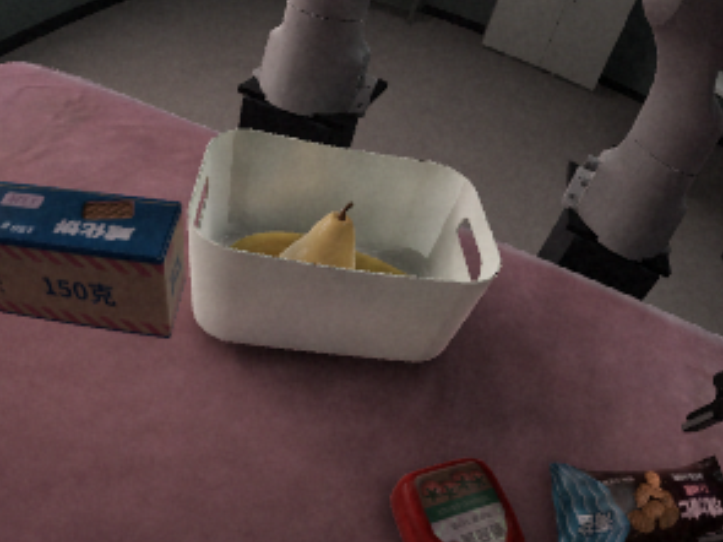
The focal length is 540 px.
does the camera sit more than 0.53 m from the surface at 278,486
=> no
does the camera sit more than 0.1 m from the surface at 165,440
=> yes
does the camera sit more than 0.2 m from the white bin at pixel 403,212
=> yes
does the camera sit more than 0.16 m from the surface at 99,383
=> yes
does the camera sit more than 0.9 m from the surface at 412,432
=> no
